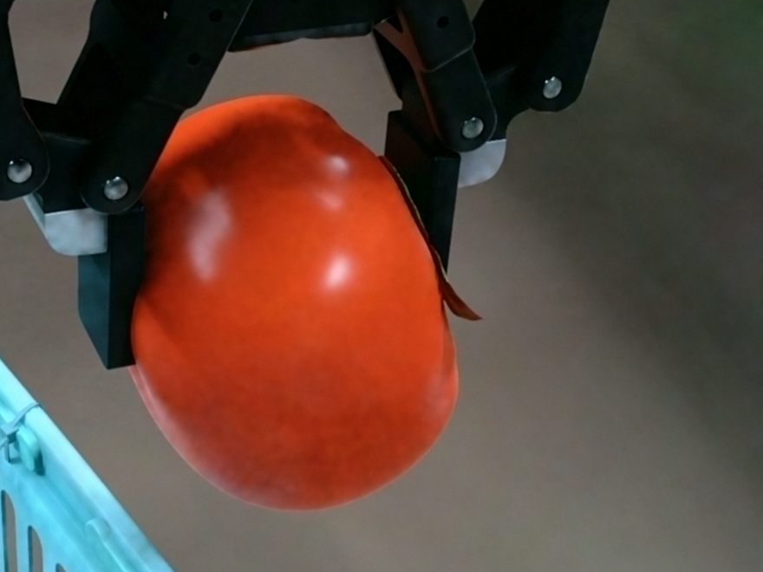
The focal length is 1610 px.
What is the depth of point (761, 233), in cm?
78.1
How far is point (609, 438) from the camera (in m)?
0.66
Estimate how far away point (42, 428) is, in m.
0.44
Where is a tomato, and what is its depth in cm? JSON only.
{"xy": [281, 378], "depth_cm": 31.0}
